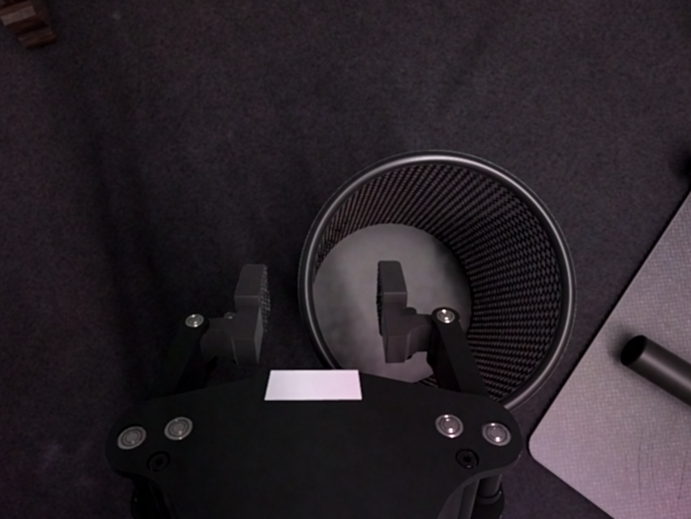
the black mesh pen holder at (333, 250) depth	26.0 centimetres.
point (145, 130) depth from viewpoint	27.1 centimetres.
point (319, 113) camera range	27.5 centimetres.
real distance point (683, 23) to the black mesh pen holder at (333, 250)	22.6 centimetres.
